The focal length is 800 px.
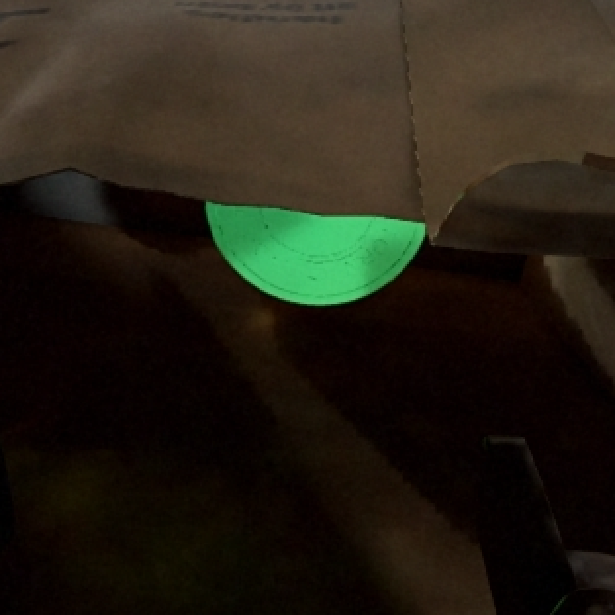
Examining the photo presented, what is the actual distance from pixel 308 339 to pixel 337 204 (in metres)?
0.284

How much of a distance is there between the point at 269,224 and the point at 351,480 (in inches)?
3.34

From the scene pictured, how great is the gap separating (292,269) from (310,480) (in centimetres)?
6.6

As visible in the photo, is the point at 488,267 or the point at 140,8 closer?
the point at 140,8

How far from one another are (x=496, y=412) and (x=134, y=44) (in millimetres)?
242

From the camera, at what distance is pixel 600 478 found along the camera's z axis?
0.891 ft

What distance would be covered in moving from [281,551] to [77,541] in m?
0.054

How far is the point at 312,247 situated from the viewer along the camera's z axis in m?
0.251

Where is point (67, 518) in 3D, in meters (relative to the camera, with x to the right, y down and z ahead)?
(-0.065, 0.056, 0.224)

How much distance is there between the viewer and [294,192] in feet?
0.225

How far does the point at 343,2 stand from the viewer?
0.112 metres

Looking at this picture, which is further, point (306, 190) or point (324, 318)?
point (324, 318)

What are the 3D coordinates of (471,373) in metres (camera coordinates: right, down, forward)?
(0.069, 0.027, 0.338)

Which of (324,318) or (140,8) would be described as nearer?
(140,8)

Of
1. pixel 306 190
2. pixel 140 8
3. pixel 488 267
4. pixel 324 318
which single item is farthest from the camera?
pixel 488 267

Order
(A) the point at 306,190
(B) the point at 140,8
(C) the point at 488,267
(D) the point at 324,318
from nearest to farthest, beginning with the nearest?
(A) the point at 306,190, (B) the point at 140,8, (D) the point at 324,318, (C) the point at 488,267

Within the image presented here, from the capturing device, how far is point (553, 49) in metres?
0.093

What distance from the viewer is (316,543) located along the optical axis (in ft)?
0.750

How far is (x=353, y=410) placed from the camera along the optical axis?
299 mm

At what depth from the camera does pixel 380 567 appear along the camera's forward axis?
0.223m

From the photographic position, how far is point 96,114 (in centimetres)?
7.6

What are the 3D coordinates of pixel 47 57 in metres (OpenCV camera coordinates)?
(-0.032, -0.031, 0.099)
